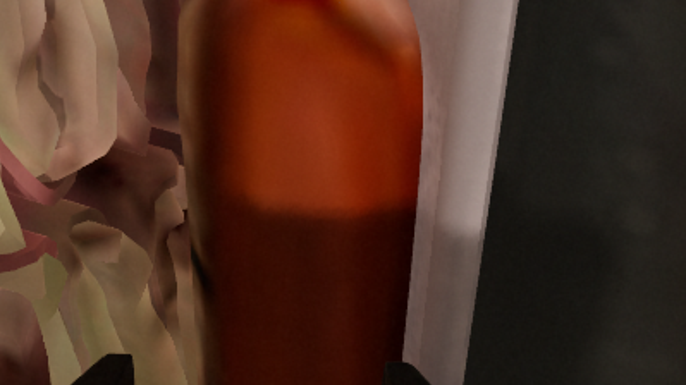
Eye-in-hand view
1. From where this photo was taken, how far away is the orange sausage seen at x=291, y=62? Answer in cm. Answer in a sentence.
The z-distance from the camera to the orange sausage seen at x=291, y=62 is 10.6cm.
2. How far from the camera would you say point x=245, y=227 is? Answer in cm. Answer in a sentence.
Seen from the camera, point x=245, y=227 lies at a depth of 11.8cm.
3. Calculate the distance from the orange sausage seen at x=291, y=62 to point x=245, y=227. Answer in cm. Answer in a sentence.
The actual distance between the orange sausage seen at x=291, y=62 and point x=245, y=227 is close to 2.2cm.
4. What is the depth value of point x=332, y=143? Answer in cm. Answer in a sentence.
Judging by eye, point x=332, y=143 is 10.9cm from the camera.
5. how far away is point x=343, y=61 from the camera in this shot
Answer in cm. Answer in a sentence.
The distance from the camera to point x=343, y=61 is 10.6cm.
